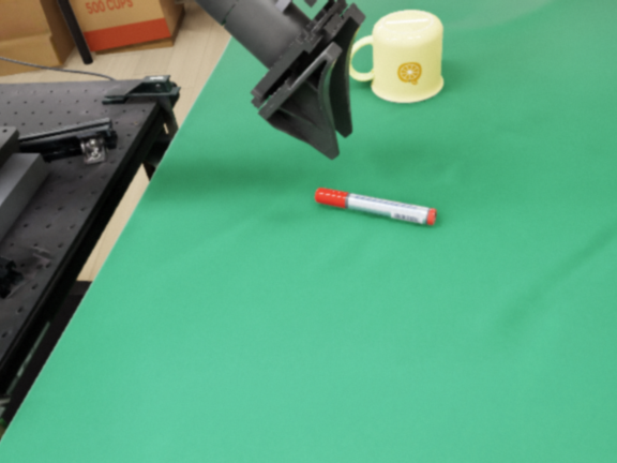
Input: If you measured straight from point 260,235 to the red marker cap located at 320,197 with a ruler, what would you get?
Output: about 0.076 m
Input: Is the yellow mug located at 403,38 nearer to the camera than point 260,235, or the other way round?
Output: point 260,235
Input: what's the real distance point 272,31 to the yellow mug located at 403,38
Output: about 0.268 m
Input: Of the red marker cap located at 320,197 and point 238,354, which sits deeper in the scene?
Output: the red marker cap located at 320,197
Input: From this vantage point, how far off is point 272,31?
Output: about 0.490 m
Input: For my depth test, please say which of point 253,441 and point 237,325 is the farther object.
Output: point 237,325
